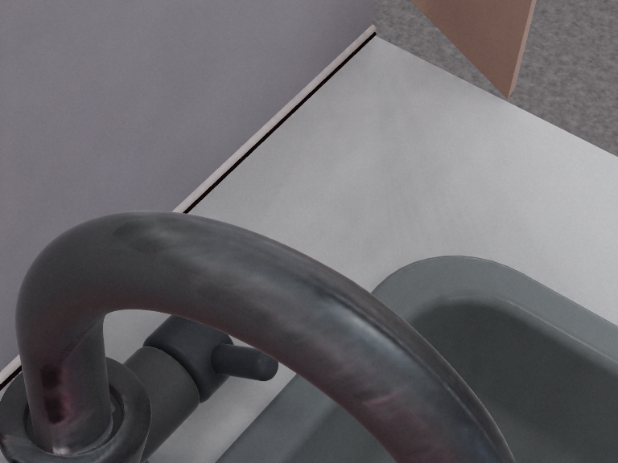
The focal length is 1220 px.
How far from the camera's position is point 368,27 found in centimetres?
49.5

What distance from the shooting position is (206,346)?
35.2 centimetres

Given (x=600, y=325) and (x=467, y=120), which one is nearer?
(x=600, y=325)

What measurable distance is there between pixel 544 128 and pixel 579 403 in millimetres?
114

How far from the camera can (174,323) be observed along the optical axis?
356 mm

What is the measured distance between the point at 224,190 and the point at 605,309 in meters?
0.14

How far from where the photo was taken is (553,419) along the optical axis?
1.382 feet

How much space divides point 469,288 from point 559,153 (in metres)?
0.08

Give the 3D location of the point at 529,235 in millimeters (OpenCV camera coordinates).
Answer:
(78, 1, 431)

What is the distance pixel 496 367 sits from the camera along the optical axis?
1.392 ft

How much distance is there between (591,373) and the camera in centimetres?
39.8

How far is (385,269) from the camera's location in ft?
1.36

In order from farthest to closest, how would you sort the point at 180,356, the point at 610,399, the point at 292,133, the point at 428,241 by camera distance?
the point at 292,133 → the point at 428,241 → the point at 610,399 → the point at 180,356

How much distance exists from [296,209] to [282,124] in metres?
0.04

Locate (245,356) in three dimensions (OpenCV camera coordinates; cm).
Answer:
(-1.8, 3.5, 34.4)

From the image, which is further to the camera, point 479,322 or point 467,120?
point 467,120

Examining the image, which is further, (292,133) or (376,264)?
(292,133)

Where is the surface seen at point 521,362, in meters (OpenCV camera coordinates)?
(0.072, 0.044, 0.415)

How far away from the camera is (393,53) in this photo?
49.2 centimetres

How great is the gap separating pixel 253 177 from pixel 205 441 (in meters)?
0.11

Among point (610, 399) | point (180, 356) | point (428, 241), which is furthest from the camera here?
point (428, 241)

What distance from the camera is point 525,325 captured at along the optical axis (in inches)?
15.94
